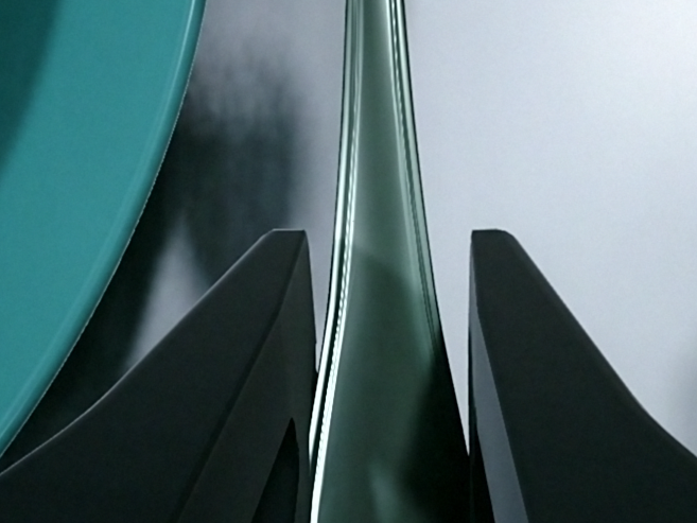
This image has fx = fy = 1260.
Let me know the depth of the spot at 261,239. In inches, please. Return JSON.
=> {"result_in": 3.7}
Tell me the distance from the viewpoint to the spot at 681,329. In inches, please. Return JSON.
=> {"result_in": 6.7}
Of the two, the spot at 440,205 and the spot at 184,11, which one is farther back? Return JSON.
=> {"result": "spot at 440,205"}
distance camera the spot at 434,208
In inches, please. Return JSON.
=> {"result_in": 7.0}
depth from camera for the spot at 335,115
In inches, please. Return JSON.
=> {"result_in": 7.1}
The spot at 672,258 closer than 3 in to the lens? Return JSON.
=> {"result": false}
